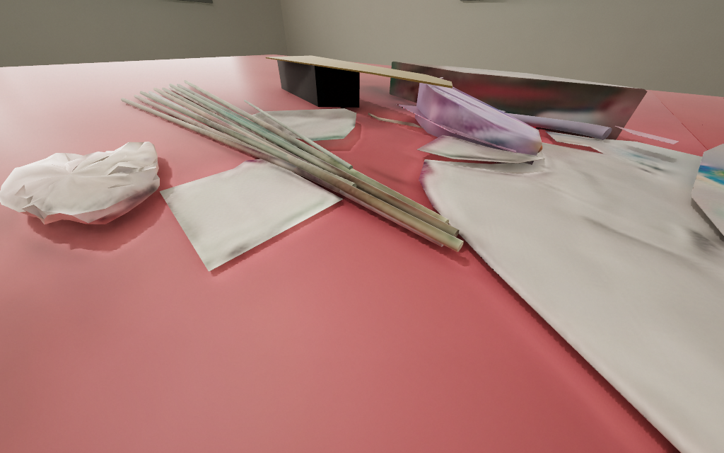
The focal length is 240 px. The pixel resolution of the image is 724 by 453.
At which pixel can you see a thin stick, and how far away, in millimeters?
[193, 122], 321 millimeters

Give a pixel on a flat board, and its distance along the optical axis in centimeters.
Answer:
(369, 69), 34.8 centimeters

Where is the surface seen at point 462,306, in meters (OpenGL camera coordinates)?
(0.048, -0.038, -0.117)

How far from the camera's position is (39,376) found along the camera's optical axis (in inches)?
3.56

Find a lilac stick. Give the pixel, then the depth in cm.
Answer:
(579,128), 29.6 cm

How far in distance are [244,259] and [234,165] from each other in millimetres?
137

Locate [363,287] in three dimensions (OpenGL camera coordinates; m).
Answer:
(0.001, -0.031, -0.125)

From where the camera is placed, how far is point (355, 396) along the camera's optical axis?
0.287 feet

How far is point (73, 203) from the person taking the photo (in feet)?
0.443

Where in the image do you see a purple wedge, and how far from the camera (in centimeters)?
(491, 126), 24.3 centimeters

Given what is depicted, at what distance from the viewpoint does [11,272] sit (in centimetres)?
12.9

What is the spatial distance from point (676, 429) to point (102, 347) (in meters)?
0.203

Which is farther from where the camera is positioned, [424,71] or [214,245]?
[424,71]

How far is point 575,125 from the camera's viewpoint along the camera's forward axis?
11.72 inches

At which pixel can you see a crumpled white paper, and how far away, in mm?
[111, 174], 161 mm

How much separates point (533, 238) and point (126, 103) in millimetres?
624

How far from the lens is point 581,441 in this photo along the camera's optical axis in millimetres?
79

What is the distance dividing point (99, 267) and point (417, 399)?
172mm

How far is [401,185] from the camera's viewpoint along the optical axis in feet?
0.689

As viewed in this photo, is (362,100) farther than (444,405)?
Yes

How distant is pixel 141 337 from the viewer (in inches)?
4.05

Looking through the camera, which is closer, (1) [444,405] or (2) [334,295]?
(1) [444,405]
